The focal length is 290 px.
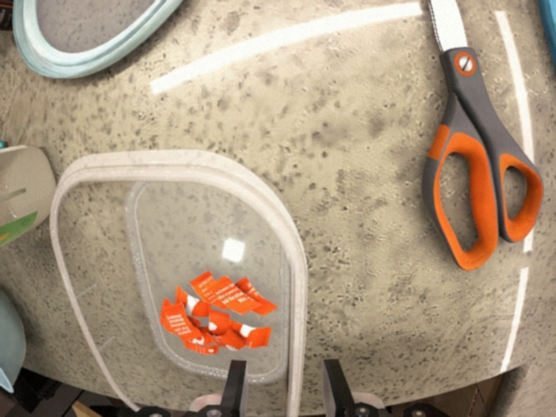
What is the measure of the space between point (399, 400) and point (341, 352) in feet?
0.28

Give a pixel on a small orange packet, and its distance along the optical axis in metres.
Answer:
[263,310], 0.169 metres

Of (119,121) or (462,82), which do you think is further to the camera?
(119,121)

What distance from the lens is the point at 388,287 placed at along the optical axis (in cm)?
15.8

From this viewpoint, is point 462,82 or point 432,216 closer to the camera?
point 462,82

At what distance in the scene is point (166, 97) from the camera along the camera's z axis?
0.472 ft

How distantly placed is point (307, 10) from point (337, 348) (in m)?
0.20

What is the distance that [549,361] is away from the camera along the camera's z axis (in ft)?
0.52

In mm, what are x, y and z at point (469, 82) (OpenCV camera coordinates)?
(90, -59, 106)

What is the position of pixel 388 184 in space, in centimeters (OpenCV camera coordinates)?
(5.7, -1.2, 14.0)

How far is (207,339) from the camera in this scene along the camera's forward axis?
18.6 centimetres

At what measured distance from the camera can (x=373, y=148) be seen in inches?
5.36

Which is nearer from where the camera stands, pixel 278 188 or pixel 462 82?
pixel 462 82

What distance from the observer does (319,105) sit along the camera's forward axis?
0.13 m

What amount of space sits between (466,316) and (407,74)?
15.8 cm

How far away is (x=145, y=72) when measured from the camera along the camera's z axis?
141 millimetres

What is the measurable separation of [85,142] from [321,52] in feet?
0.52

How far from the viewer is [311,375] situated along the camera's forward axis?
191 millimetres
